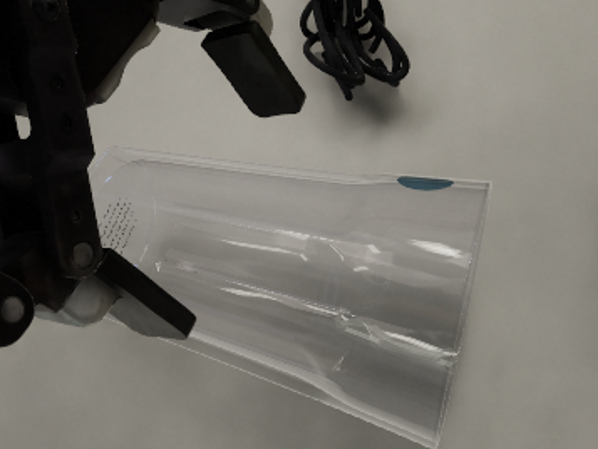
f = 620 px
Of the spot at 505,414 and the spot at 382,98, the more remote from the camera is the spot at 382,98.
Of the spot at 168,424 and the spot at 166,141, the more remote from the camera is the spot at 166,141.
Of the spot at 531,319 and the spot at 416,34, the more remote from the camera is the spot at 416,34.
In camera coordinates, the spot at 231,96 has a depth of 34.8 centimetres.
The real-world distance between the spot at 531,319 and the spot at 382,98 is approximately 14.6 centimetres.
